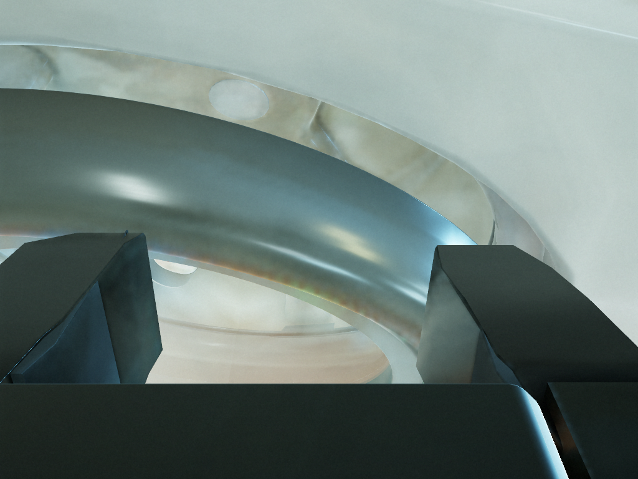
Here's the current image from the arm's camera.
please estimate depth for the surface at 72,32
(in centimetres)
12.0 centimetres
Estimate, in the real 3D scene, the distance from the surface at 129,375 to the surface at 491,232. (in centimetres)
18.4 centimetres
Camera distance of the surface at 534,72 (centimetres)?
11.7 centimetres
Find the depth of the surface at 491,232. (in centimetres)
24.7 centimetres
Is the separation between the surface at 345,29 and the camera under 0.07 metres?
No
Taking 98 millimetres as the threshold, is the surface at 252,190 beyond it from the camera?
Yes
